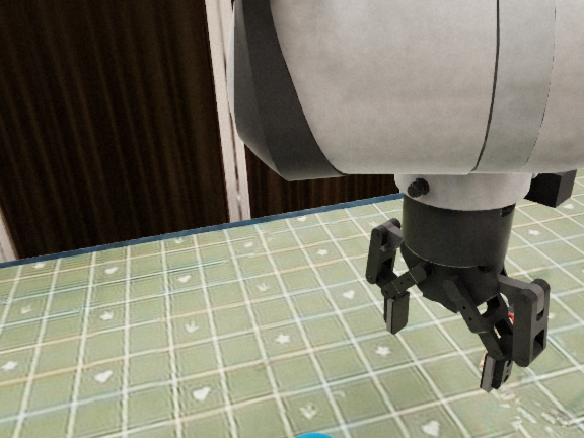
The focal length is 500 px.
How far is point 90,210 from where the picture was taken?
108.9 centimetres

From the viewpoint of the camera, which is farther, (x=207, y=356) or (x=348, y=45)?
(x=207, y=356)

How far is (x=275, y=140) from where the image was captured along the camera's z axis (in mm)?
214

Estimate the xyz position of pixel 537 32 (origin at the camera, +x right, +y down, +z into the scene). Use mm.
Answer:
(88, -67, 184)

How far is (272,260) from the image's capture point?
0.681 m

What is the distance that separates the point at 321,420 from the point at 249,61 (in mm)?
354

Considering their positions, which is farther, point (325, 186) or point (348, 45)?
point (325, 186)

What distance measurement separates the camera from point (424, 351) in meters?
0.521

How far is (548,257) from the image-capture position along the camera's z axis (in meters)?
0.657

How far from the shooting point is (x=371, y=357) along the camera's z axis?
0.516 metres

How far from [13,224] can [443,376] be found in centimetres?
95.7

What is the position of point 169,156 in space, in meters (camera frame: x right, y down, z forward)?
(-0.261, -0.133, 1.068)

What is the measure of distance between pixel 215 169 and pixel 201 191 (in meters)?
0.060

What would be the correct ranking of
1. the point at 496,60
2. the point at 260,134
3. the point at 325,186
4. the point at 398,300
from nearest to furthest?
the point at 496,60 → the point at 260,134 → the point at 398,300 → the point at 325,186

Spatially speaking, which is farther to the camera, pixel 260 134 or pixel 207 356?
pixel 207 356

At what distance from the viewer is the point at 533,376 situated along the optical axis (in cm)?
48.6

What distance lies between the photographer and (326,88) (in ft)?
0.654

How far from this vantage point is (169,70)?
0.987 meters

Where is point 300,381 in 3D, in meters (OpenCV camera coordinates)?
(0.008, 0.159, 0.492)

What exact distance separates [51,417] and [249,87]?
41.2 cm

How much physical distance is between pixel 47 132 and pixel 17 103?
0.240 ft

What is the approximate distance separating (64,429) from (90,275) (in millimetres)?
253

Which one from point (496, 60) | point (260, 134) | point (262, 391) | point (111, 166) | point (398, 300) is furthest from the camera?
point (111, 166)
